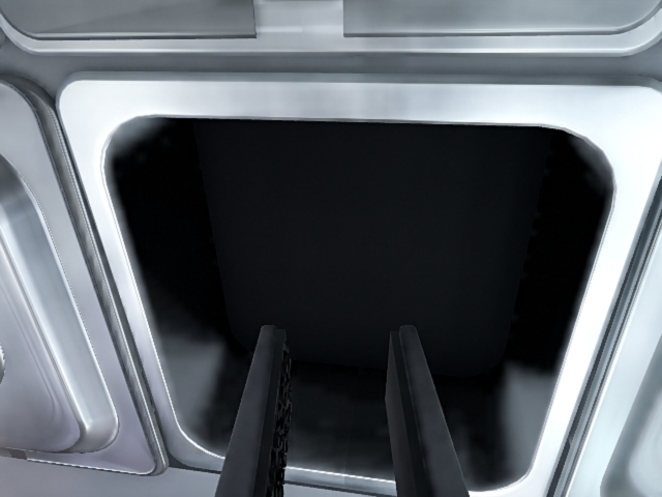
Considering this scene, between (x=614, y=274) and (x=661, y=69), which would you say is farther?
(x=614, y=274)

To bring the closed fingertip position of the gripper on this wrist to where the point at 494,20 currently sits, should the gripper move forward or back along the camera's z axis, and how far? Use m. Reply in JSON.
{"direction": "back", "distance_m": 0.022}

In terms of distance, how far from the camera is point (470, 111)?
0.388 ft

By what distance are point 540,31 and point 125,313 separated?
15.5 centimetres

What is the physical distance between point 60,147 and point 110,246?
3.5 centimetres

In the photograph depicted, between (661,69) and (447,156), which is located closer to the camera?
(661,69)

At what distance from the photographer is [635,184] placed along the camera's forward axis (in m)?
0.121

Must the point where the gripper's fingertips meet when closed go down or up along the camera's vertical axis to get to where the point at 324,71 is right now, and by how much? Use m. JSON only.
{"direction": "up", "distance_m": 0.075}

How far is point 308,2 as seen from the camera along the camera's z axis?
0.112 m

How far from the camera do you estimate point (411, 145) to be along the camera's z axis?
188mm

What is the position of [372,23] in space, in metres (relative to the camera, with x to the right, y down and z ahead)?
(0.010, -0.051, 0.111)

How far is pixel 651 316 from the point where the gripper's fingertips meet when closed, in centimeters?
8.9

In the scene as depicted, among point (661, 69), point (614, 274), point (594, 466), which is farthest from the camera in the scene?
point (594, 466)

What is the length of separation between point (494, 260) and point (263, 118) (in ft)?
0.410

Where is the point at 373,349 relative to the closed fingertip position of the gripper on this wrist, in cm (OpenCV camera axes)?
(2.0, 2.1, 11.8)

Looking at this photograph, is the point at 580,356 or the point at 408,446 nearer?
the point at 408,446

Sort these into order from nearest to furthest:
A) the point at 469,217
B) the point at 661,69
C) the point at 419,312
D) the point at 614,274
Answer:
the point at 661,69 < the point at 614,274 < the point at 469,217 < the point at 419,312

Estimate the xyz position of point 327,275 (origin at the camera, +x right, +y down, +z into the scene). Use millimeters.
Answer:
(-2, 13, 227)

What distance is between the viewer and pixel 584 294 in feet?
0.460

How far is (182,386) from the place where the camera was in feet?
0.679

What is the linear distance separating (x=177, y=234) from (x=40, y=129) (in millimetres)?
65

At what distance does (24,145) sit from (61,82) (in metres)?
0.023

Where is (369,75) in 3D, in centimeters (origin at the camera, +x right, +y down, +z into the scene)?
(0.9, -4.2, 11.9)

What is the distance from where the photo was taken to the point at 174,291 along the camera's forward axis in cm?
19.3

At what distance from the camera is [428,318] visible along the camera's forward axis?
231 mm

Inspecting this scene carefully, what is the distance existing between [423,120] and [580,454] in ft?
0.421

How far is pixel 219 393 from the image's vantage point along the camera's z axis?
0.235m
